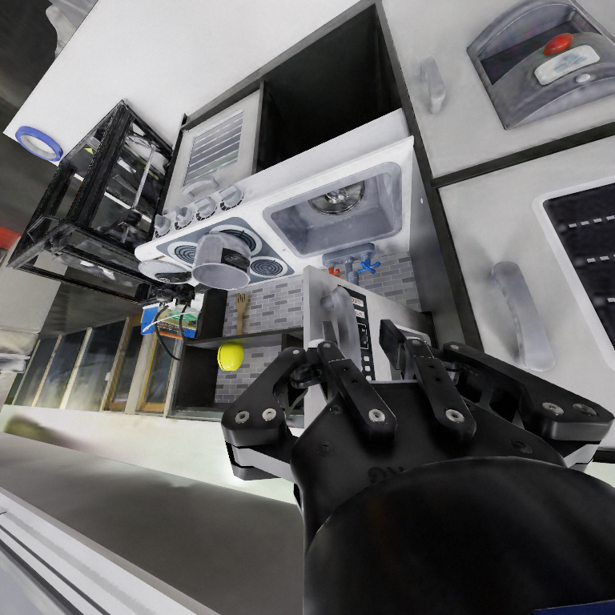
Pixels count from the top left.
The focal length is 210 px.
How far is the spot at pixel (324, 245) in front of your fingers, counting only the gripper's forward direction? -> roughly 0.393 m
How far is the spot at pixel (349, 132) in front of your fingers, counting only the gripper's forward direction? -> roughly 0.296 m
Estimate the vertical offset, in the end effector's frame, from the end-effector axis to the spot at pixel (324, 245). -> 0.040 m up
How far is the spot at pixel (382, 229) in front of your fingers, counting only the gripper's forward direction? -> roughly 0.357 m
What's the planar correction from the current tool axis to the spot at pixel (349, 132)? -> 0.028 m right / 0.235 m up
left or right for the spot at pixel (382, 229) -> right
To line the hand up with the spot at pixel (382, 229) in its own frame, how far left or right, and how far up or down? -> 0.122 m right / 0.078 m up
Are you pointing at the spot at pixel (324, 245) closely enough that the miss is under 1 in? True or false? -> false
